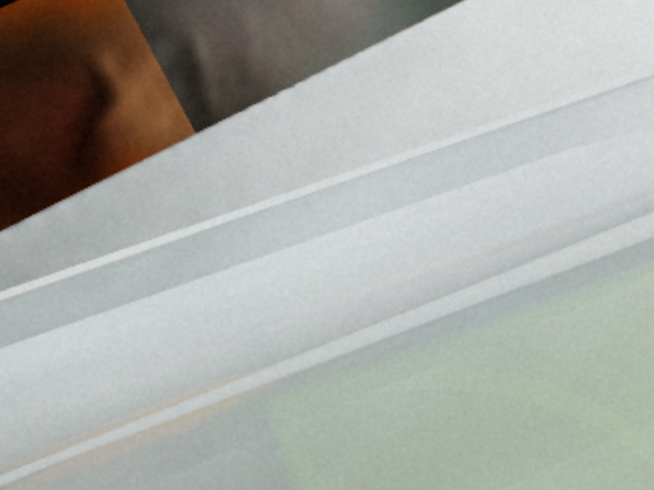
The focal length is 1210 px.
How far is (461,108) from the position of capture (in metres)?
0.327

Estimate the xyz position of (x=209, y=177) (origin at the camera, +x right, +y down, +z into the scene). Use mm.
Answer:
(-29, -17, 303)

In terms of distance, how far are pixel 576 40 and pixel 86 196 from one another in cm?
14.2

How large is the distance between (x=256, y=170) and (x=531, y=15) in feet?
0.295

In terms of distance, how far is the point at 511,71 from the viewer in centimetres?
33.2

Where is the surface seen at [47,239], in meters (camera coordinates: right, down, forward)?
(-0.067, -0.001, 0.289)

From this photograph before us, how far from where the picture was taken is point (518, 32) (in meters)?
0.333

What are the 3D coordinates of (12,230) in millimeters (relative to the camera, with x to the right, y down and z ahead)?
(-75, -4, 286)

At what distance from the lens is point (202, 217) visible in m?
0.302

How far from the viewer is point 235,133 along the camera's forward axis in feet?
1.002

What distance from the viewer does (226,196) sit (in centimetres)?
30.4

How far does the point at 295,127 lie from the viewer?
31.1 centimetres

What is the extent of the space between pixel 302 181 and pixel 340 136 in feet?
0.051

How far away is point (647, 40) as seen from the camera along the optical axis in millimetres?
346

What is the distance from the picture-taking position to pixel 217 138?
30.4 centimetres
